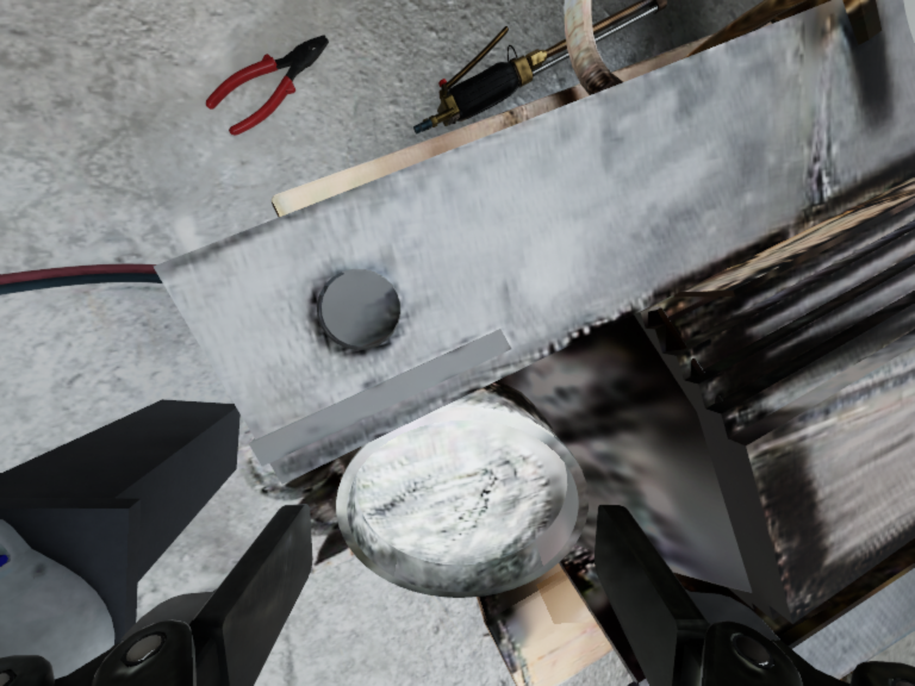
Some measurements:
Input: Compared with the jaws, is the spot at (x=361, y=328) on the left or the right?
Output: left
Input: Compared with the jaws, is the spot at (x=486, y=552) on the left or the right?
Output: right
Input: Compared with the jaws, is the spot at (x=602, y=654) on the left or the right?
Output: right
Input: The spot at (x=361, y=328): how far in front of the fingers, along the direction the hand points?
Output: about 3.1 centimetres
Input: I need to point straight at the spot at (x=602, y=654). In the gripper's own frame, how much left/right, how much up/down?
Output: right by 7.3 centimetres; down by 10.8 centimetres
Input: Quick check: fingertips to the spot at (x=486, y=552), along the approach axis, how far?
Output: about 0.6 centimetres
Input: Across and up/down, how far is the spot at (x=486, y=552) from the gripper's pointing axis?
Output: right by 1.1 centimetres; down by 2.0 centimetres
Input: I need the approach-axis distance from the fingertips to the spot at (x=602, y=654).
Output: about 4.4 centimetres
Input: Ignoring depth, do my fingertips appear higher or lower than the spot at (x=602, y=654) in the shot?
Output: higher
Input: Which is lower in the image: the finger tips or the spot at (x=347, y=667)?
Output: the spot at (x=347, y=667)
